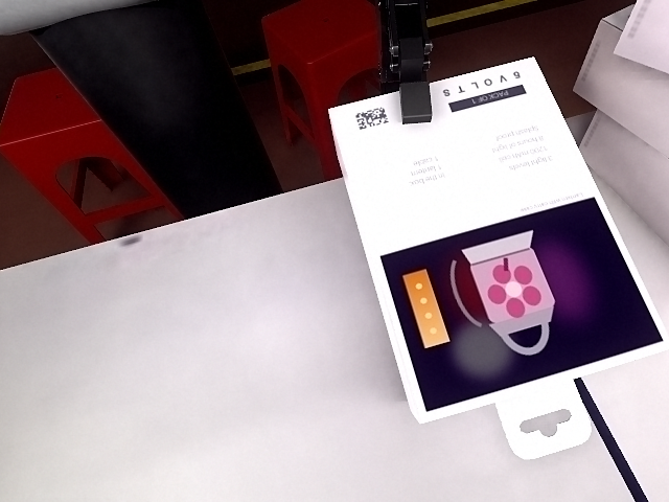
Operator: How wide is the closed box at (x=534, y=311) where the fingers would close on it? (Unit: m) Roughly is fine. Tell me briefly.
Robot: From the image, the width of the closed box at (x=534, y=311) is estimated at 0.12m.
Operator: Please report the distance between the lens and the closed box at (x=534, y=311). (Unit: m) Roughly is fine. Tell me briefly.
Robot: The closed box at (x=534, y=311) lies at roughly 0.18m from the camera.
Operator: From end to end, how long is the closed box at (x=534, y=311)? (Unit: m) Roughly is fine. Tell me briefly.
Robot: Based on the photo, the length of the closed box at (x=534, y=311) is estimated at 0.19m.
